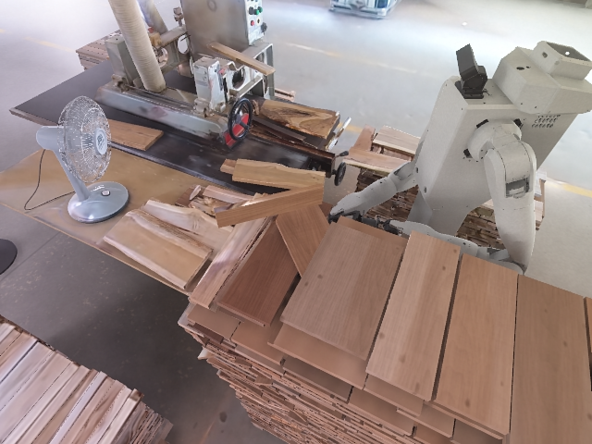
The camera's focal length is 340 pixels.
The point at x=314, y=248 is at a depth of 1.05 m.
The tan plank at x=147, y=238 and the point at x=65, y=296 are 1.33 m apart.
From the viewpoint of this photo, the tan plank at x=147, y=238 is 1.47 m away.
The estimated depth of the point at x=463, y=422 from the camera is 0.78 m.
